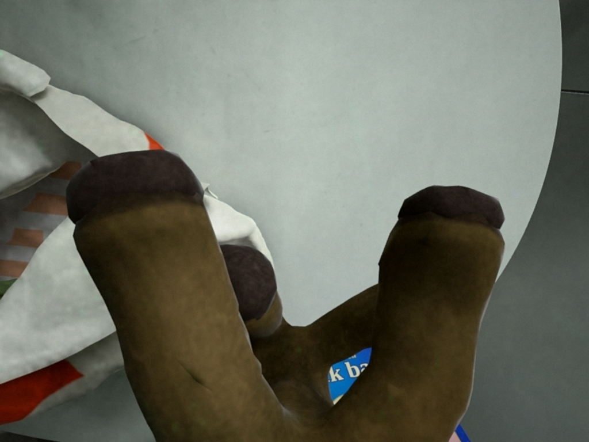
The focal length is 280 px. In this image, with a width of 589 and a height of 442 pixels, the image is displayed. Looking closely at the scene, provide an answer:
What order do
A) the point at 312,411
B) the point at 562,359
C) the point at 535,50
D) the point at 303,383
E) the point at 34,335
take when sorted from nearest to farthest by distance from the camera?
the point at 312,411 < the point at 303,383 < the point at 34,335 < the point at 535,50 < the point at 562,359

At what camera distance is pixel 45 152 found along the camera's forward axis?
22.8cm

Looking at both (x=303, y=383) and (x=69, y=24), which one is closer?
(x=303, y=383)

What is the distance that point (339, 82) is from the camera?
26.2 cm

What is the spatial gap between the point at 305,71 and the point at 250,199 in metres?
0.139

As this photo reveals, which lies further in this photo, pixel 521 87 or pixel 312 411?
pixel 521 87

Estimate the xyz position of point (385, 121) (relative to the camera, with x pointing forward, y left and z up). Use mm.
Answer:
(287, -95, 103)

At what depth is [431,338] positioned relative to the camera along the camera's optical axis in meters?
0.072

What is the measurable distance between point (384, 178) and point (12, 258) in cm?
42.0

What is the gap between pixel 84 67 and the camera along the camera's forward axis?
22.9 centimetres

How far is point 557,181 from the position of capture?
0.645m

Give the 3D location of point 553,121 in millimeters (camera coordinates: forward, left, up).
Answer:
(315, -296, 113)

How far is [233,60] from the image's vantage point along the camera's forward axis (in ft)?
0.792

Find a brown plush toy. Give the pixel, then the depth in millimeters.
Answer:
[196, 344], 50 millimeters

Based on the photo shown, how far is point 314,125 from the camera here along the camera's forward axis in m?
0.278

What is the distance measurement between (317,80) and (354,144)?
74mm

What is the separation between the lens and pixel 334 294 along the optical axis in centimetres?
39.8

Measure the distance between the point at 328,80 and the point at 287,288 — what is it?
0.259m
